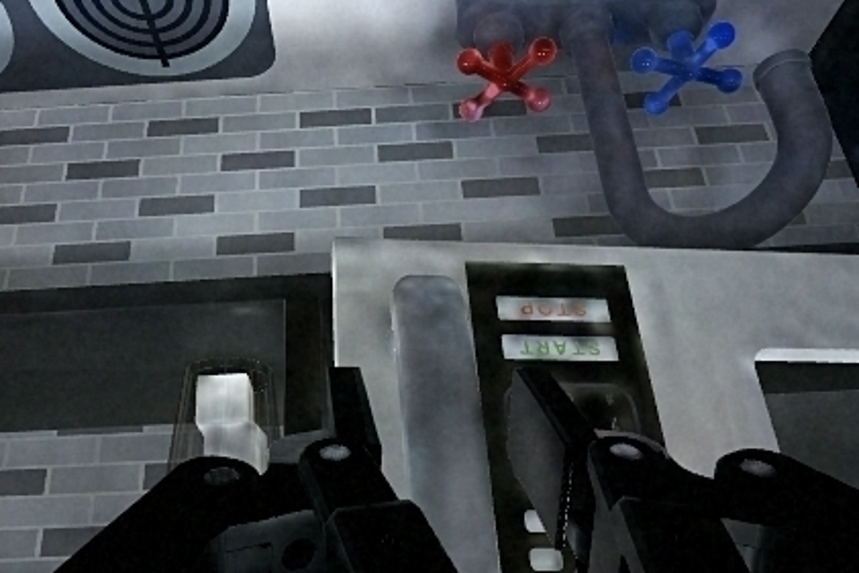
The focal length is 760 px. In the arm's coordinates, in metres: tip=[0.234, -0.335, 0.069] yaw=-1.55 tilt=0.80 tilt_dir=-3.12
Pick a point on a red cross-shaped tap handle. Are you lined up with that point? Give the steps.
Red cross-shaped tap handle: pixel (500, 68)
Going straight down, the gripper lands at: (426, 338)
Error right in the picture: about 0.071 m
Error up in the picture: about -0.118 m (measured in the arm's xy plane; from this camera angle, the point appears above the landing spot)
Picture right, in the arm's axes = (cos(yaw), sin(yaw)) = (cos(-1.55), sin(-1.55)) = (0.021, -1.000)
Picture up, in the arm's axes = (-sin(yaw), cos(yaw)) = (1.000, 0.021)
Move = error right * picture right + error up * picture up = 0.071 * (0.021, -1.000) + (-0.118) * (1.000, 0.021) = (-0.117, -0.073) m
New position = tip + move = (0.234, -0.335) + (-0.117, -0.073) = (0.117, -0.408) m
Distance to move = sqrt((-0.117)^2 + (-0.073)^2) = 0.138 m
Lined up (within 0.02 m)? 0.138 >= 0.02, so no
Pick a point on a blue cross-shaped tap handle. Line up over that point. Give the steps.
Blue cross-shaped tap handle: pixel (645, 58)
Going straight down, the gripper lands at: (426, 338)
Error right in the picture: about 0.136 m
Error up in the picture: about -0.105 m (measured in the arm's xy plane; from this camera angle, the point appears above the landing spot)
Picture right, in the arm's axes = (cos(yaw), sin(yaw)) = (cos(-1.55), sin(-1.55)) = (0.021, -1.000)
Picture up, in the arm's axes = (-sin(yaw), cos(yaw)) = (1.000, 0.021)
Move = error right * picture right + error up * picture up = 0.136 * (0.021, -1.000) + (-0.105) * (1.000, 0.021) = (-0.102, -0.138) m
New position = tip + move = (0.234, -0.335) + (-0.102, -0.138) = (0.132, -0.473) m
Distance to move = sqrt((-0.102)^2 + (-0.138)^2) = 0.172 m
Already lined up (within 0.02 m)? 0.172 >= 0.02, so no
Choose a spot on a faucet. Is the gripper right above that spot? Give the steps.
Faucet: pixel (782, 90)
Going straight down, the gripper lands at: (426, 338)
Error right in the picture: about 0.162 m
Error up in the picture: about -0.063 m (measured in the arm's xy plane; from this camera angle, the point appears above the landing spot)
Picture right, in the arm's axes = (cos(yaw), sin(yaw)) = (cos(-1.55), sin(-1.55)) = (0.021, -1.000)
Picture up, in the arm's axes = (-sin(yaw), cos(yaw)) = (1.000, 0.021)
Move = error right * picture right + error up * picture up = 0.162 * (0.021, -1.000) + (-0.063) * (1.000, 0.021) = (-0.060, -0.163) m
New position = tip + move = (0.234, -0.335) + (-0.060, -0.163) = (0.174, -0.498) m
Distance to move = sqrt((-0.060)^2 + (-0.163)^2) = 0.174 m
Lined up (within 0.02 m)? 0.174 >= 0.02, so no
